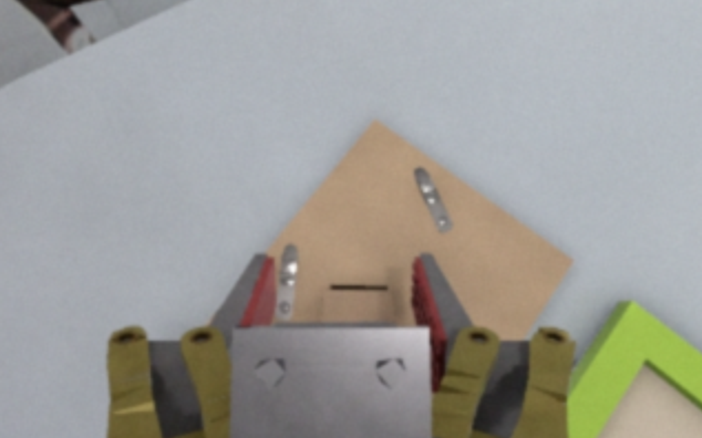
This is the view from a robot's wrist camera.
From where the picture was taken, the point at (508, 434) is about 135 millimeters away.
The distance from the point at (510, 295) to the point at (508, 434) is 121 millimeters.
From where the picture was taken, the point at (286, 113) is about 270 millimeters away.
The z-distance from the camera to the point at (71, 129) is 265 millimeters.
